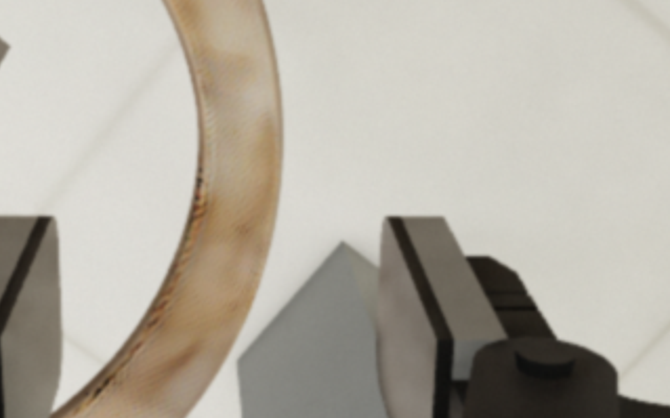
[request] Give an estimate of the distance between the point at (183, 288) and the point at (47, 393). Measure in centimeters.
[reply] The point at (47, 393) lies at a distance from the point at (183, 288) of about 5.7 cm.
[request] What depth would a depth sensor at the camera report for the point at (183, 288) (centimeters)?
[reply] Looking through the camera, the point at (183, 288) is about 20.1 cm away.
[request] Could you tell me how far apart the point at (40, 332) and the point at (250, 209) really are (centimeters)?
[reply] A string stretched from the point at (40, 332) to the point at (250, 209) would measure 6.2 cm.
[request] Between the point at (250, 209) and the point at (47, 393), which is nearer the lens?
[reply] Out of the point at (47, 393) and the point at (250, 209), closest to the camera is the point at (47, 393).
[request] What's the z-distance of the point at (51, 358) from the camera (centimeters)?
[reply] The point at (51, 358) lies at roughly 14.8 cm from the camera.
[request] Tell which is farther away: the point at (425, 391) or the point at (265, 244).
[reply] Of the point at (425, 391) and the point at (265, 244), the one farther from the camera is the point at (265, 244).
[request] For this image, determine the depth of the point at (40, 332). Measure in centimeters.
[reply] The depth of the point at (40, 332) is 14.0 cm.
